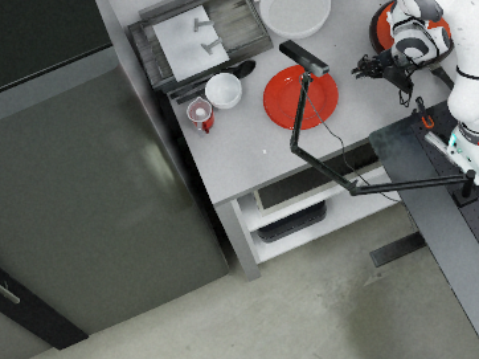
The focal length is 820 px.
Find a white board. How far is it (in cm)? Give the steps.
Pixel: (180, 32)
Endpoints: (165, 54), (215, 31)
Apparent span = √((215 − 165)² + (54 − 31)²) = 55 px
True span ≈ 20.2 cm
Depth = focal length × true span ÷ apparent span = 820 × 20.2 ÷ 55 = 301.2 cm
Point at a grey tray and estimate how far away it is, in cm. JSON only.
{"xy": [232, 19], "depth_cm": 304.6}
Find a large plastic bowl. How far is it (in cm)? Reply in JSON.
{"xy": [285, 5], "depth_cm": 308.0}
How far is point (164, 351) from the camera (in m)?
3.501
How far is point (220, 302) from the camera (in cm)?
356.6
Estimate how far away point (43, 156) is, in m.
2.232
